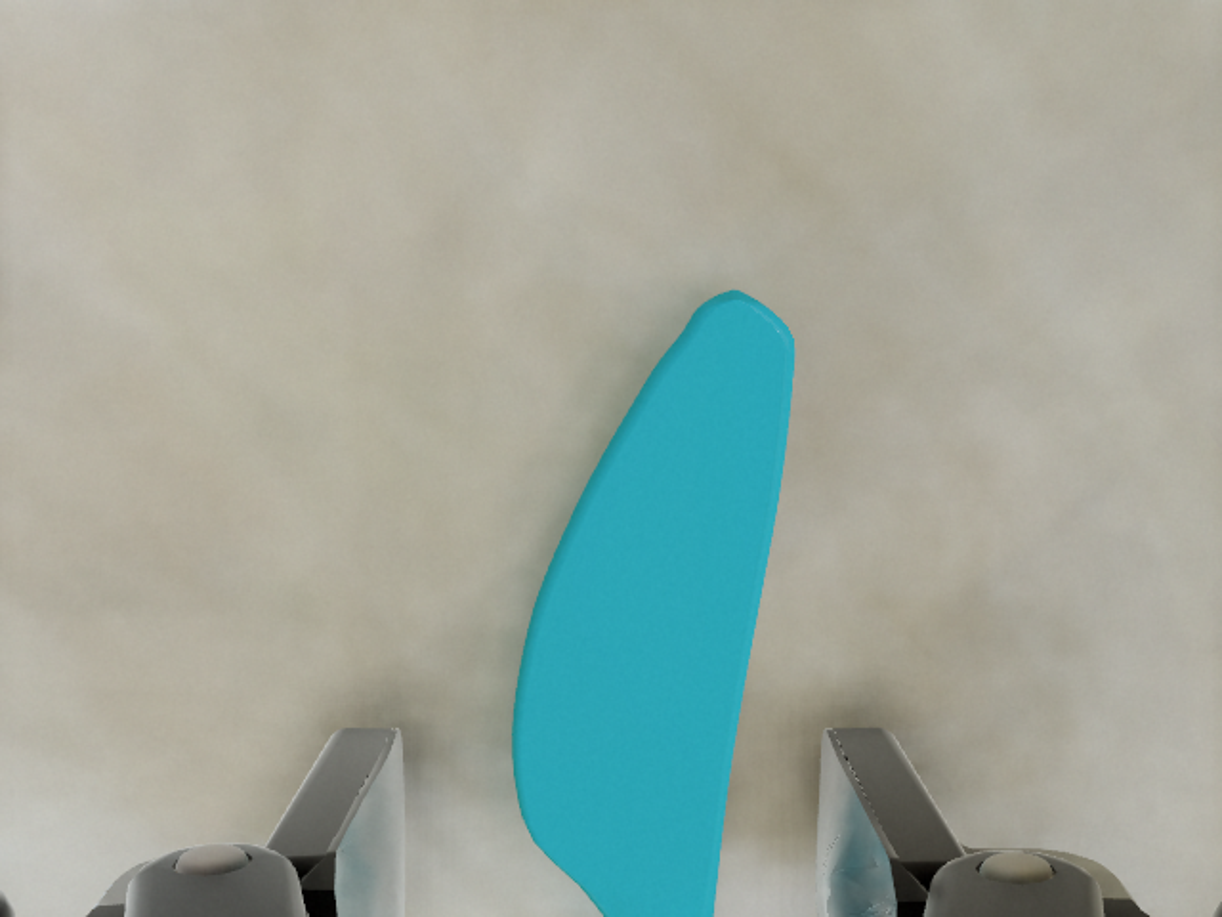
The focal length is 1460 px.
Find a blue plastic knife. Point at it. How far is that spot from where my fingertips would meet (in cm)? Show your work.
Where the fingertips would meet: at (615, 820), depth ≈ 15.1 cm
Blue plastic knife: at (631, 660), depth ≈ 14.3 cm
Ahead = object depth - fingertip depth = 14.3 - 15.1 = -0.8 cm
Right of the fingertips ≈ 0.1 cm
Down from the fingertips ≈ -1.8 cm
Total distance = sqrt(ahead^2 + right^2 + down^2) = sqrt((-0.8)^2 + 0.1^2 + (-1.8)^2) = 2.0 cm
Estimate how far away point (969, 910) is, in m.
0.097
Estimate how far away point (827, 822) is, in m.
0.141
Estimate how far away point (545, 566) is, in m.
0.143
